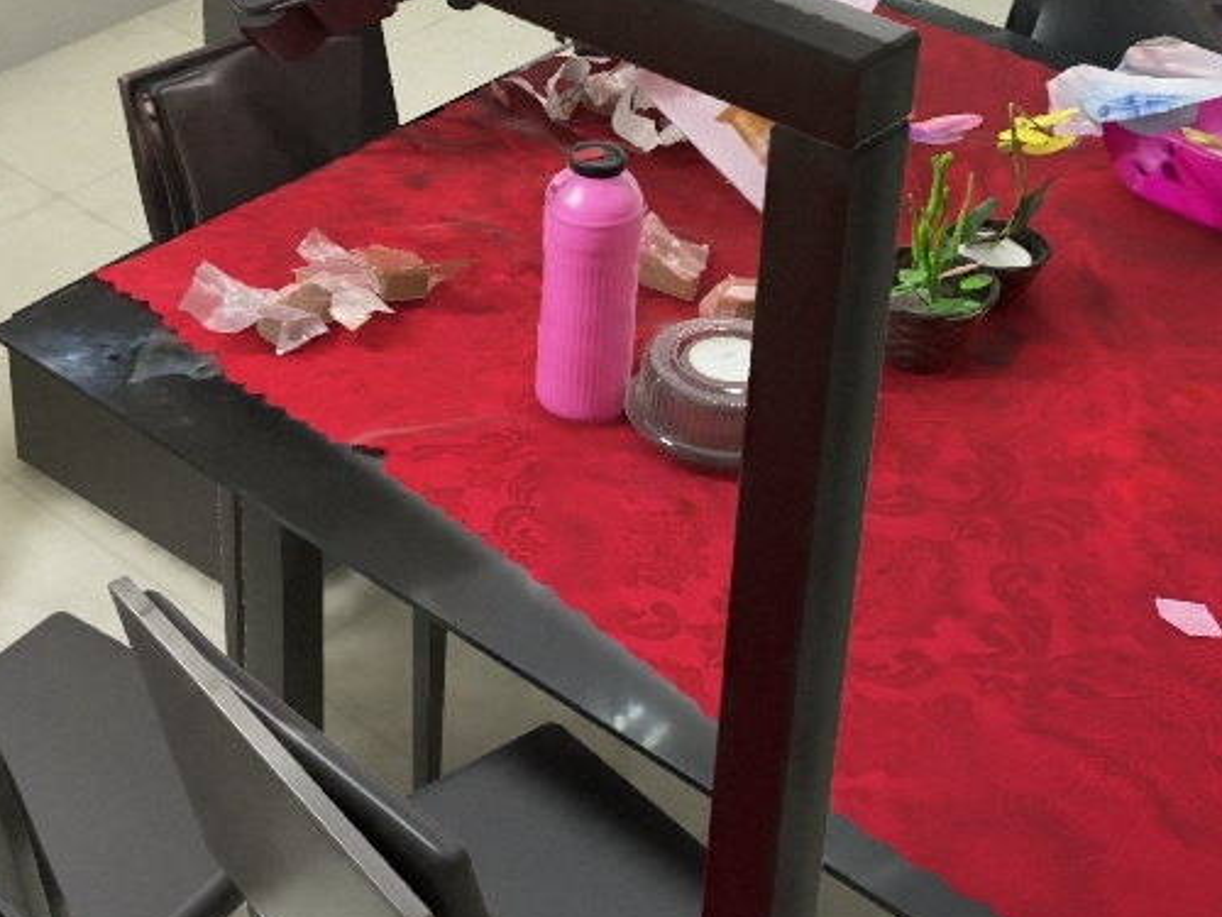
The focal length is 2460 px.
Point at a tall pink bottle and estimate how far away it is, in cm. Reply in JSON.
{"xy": [600, 216], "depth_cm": 246.0}
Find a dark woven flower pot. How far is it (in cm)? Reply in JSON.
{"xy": [959, 294], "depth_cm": 269.5}
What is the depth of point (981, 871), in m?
2.05
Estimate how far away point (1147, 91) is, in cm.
287.3
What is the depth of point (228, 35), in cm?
340.6
